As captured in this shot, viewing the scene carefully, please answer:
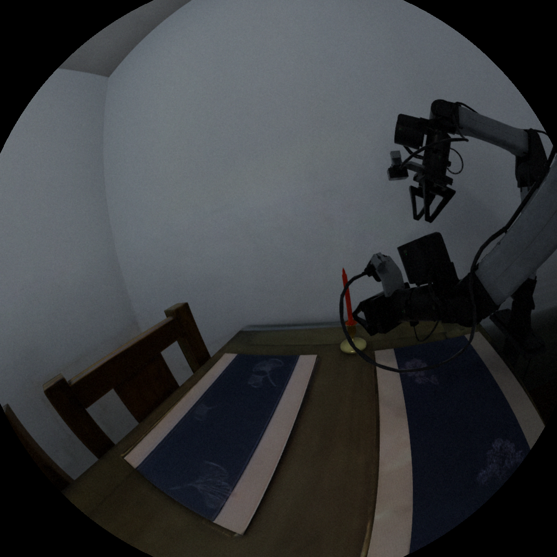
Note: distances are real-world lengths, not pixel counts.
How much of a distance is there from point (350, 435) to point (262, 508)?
7.21 inches

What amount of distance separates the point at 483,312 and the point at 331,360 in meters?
0.38

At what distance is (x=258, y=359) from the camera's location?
56.0 cm

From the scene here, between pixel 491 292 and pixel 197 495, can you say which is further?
pixel 197 495

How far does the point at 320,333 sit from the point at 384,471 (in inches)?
18.49

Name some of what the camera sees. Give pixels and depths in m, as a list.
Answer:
- blue placemat [228, 478]: 0.215 m

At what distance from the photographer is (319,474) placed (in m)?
0.21

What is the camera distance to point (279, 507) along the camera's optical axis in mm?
162

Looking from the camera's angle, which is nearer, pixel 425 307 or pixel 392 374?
pixel 425 307

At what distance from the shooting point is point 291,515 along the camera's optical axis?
147mm

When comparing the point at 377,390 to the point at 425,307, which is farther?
the point at 377,390

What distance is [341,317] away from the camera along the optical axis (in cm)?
27.1

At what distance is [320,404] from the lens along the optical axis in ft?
1.16

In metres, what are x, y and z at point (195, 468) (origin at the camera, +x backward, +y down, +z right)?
(-0.234, 0.323, -0.142)

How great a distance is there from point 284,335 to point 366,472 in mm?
506

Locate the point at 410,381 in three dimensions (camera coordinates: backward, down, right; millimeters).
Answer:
(-325, 203, 261)

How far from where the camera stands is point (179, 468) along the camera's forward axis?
23.1 cm

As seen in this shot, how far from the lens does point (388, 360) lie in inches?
16.15
